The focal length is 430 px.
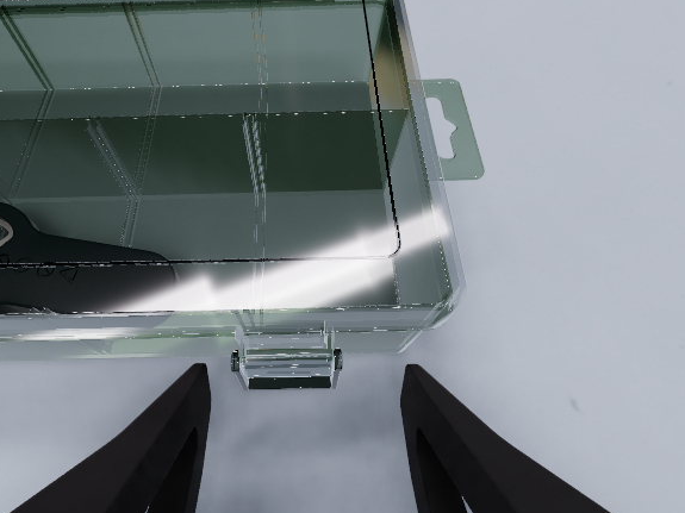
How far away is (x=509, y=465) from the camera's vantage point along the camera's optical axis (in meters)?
0.067

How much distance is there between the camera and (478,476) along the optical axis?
2.64 inches

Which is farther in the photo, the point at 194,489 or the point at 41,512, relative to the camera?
the point at 194,489

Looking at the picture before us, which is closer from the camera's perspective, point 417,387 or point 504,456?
point 504,456

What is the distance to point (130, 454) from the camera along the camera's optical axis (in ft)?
0.207

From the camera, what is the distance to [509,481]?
63 millimetres

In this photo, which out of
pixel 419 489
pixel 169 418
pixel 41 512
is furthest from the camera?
pixel 419 489

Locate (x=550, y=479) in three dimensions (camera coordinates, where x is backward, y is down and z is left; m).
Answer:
(-0.064, 0.032, -0.029)

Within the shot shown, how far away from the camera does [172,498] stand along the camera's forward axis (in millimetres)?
84

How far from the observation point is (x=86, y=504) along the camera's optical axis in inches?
2.05

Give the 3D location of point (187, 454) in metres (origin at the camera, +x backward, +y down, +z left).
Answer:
(-0.090, 0.044, 0.035)

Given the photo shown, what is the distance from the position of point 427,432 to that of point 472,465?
0.82 inches

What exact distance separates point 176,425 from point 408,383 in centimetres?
5.4

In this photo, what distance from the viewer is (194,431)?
9.2cm

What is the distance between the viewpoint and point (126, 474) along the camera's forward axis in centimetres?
5.8

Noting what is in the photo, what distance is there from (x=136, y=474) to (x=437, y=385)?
6.1 cm

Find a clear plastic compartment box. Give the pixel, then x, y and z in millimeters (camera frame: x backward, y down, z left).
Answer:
(136,130), at (-112, -34, 57)
